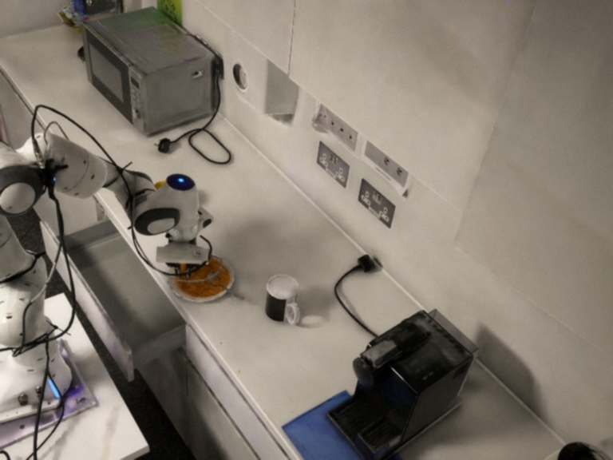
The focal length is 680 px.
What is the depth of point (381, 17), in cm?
125.2
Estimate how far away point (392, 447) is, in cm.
157.4
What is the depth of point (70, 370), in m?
1.819
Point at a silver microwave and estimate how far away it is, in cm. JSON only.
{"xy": [145, 65], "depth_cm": 227.7}
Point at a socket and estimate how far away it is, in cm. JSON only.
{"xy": [385, 214], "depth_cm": 192.9}
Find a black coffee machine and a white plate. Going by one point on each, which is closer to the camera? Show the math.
Black coffee machine: pixel (393, 394), depth ≈ 151.8 cm
White plate: pixel (201, 291), depth ≈ 189.1 cm
Comparison: 151.8 < 189.1
Closer: black coffee machine
